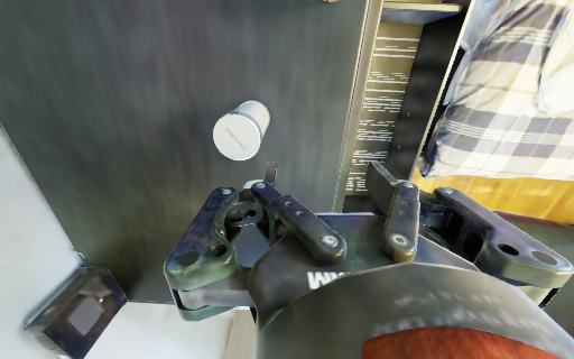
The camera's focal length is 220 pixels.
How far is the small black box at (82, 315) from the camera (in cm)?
42.3
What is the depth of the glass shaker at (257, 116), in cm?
23.9
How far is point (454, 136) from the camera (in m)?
0.882
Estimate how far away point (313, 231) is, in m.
0.082
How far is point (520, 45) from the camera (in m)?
0.708
